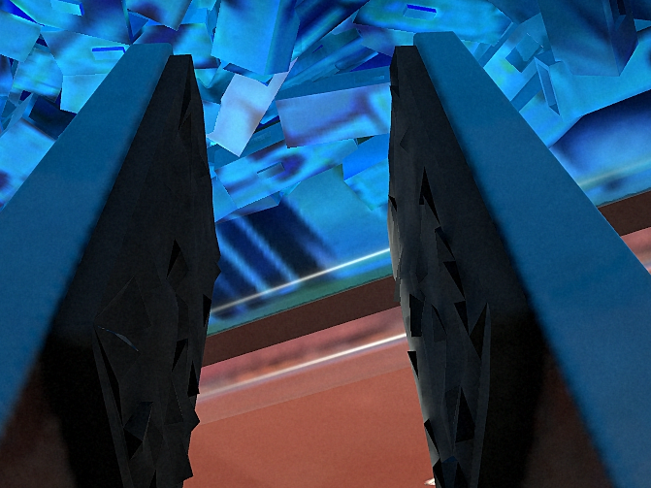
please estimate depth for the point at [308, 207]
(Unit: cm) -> 15.4 centimetres
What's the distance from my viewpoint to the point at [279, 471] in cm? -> 32.3 centimetres
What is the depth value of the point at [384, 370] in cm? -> 14.7 centimetres
